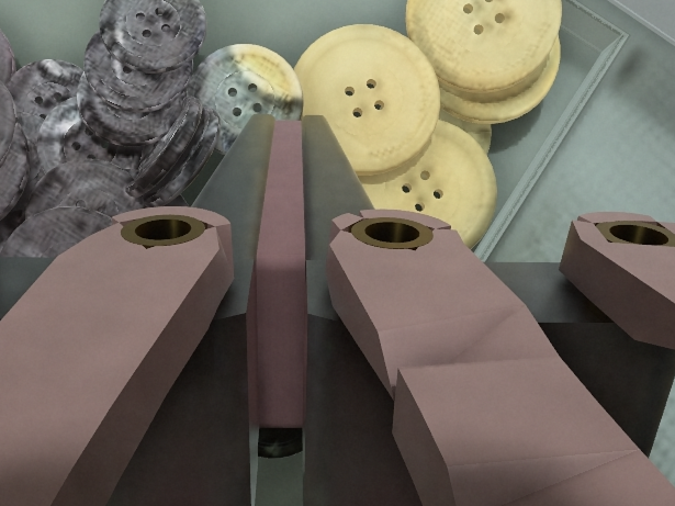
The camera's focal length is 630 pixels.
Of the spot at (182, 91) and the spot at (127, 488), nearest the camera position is the spot at (127, 488).
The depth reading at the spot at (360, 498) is 50 mm.
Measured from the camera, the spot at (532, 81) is 128 mm away.
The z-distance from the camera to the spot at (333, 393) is 46 mm.
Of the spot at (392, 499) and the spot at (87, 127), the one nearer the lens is the spot at (392, 499).
